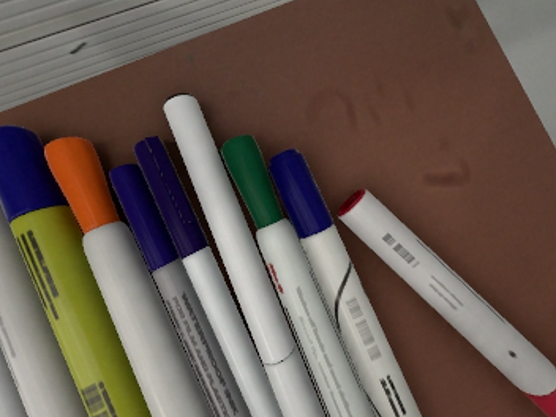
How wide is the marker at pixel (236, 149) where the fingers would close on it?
0.014 m
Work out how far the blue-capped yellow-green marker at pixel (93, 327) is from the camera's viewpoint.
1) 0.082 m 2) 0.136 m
1
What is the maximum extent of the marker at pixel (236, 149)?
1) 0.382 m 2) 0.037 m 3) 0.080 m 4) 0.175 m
2
